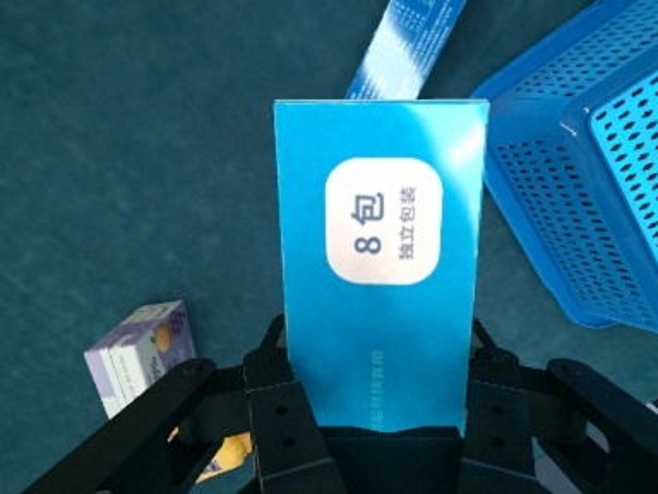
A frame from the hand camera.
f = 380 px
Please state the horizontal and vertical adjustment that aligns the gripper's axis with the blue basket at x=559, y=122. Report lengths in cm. Right 12.3 cm, up 8.3 cm.
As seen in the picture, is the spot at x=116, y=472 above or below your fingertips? Below.
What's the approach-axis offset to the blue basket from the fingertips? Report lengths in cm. 11.9 cm.
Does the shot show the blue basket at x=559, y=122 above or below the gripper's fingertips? Above.
